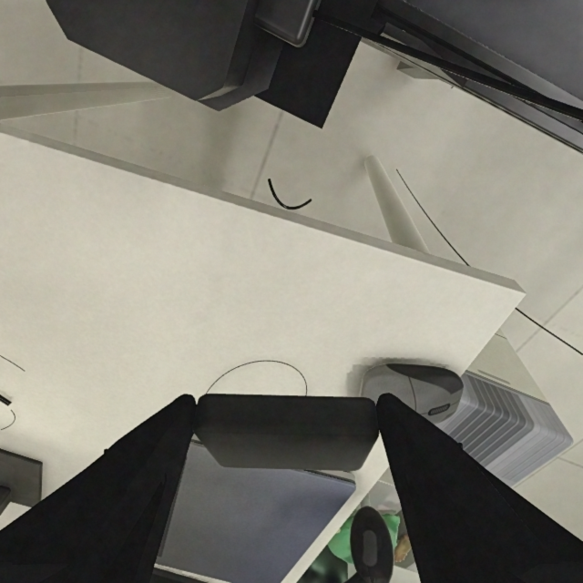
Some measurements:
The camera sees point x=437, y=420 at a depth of 13.9 inches.
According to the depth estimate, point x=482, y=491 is 2.9 inches from the camera.
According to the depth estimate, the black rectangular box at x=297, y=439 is 4.2 inches from the camera.
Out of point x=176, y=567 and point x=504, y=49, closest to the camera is point x=504, y=49.
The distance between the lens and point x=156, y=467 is 3.4 inches.
